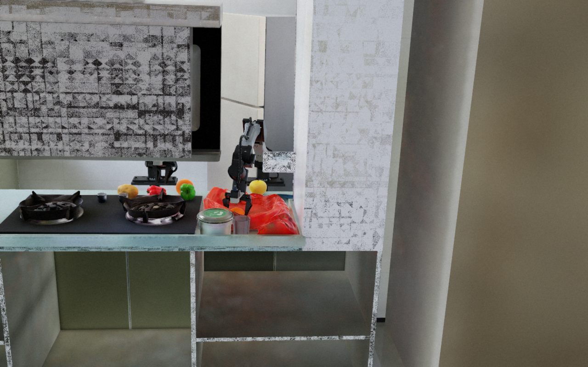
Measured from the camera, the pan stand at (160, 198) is 8.6 feet away.
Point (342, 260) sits 10.0 feet from the camera.
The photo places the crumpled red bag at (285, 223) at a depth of 7.7 feet.
